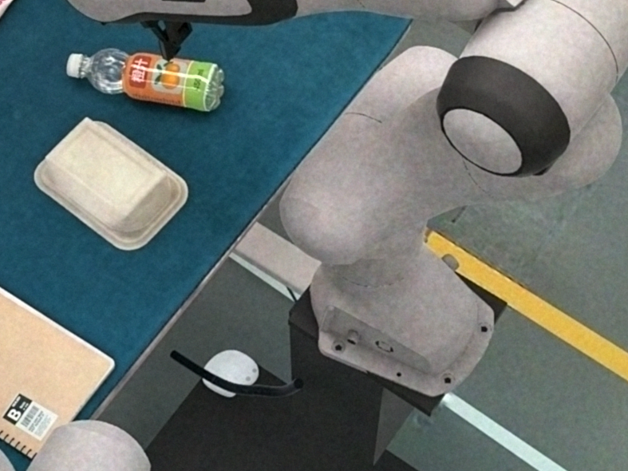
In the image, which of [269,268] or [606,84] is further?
[269,268]

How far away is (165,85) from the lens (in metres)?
1.704

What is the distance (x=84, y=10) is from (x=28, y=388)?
0.567m

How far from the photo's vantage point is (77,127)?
5.503ft

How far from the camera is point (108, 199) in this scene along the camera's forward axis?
1629 millimetres

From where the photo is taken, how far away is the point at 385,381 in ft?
5.109

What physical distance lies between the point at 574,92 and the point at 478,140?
76 mm

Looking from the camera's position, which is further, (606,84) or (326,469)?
(326,469)

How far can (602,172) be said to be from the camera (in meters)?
1.084

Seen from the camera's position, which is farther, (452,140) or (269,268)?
(269,268)

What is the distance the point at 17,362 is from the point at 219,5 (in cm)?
66.5

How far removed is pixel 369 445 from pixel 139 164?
20.08 inches

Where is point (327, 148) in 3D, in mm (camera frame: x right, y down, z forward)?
(13, -83, 1265)

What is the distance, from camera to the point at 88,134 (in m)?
1.673

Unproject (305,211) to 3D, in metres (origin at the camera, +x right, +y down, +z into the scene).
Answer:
(-0.008, -0.022, 1.246)

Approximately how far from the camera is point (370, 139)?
4.006ft

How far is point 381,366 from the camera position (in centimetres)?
156.3
